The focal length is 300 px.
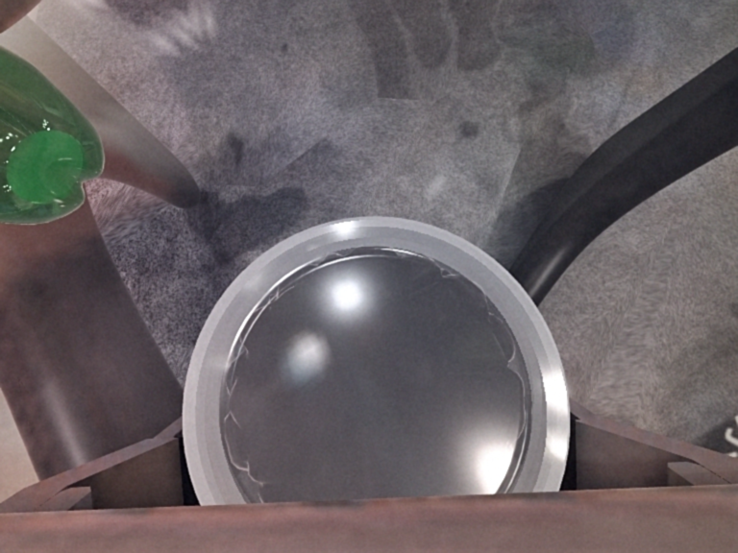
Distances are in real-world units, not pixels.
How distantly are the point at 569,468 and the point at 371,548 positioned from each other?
64mm

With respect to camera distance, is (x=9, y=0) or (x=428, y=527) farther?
(x=9, y=0)

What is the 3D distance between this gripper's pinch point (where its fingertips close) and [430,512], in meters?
0.056

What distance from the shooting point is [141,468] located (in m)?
0.064

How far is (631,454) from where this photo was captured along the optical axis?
0.060 metres

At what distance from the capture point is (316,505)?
0.124ft

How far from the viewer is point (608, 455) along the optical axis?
0.064 m

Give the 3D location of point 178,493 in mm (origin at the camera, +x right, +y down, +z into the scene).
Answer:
(-45, 51, 70)

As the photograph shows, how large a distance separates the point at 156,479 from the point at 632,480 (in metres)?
0.101

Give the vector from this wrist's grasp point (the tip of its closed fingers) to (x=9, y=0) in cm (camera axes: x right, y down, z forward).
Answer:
(-15.8, -16.4, 4.0)

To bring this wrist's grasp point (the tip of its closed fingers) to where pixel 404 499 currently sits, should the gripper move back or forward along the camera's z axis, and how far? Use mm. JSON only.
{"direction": "back", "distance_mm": 51}

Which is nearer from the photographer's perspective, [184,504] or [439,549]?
[439,549]

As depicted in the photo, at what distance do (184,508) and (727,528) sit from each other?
62 millimetres

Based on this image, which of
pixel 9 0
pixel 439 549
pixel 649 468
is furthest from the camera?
pixel 9 0

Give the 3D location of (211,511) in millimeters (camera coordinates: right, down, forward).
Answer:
(-20, 30, 38)

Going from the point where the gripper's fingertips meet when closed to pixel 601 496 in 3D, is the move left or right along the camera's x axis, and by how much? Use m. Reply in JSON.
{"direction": "right", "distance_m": 0.027}

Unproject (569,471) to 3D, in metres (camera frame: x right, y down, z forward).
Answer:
(0.047, 0.046, 0.070)

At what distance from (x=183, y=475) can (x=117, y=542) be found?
45 mm

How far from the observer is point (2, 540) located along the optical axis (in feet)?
0.112

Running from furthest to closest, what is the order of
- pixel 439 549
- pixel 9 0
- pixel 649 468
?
pixel 9 0
pixel 649 468
pixel 439 549

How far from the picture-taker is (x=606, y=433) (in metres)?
0.064

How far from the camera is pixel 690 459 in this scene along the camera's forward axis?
0.173 feet

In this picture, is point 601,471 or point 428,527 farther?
point 601,471

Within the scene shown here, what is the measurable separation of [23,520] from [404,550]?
0.157 ft

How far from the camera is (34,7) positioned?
0.469ft

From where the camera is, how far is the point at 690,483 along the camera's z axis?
0.155 ft
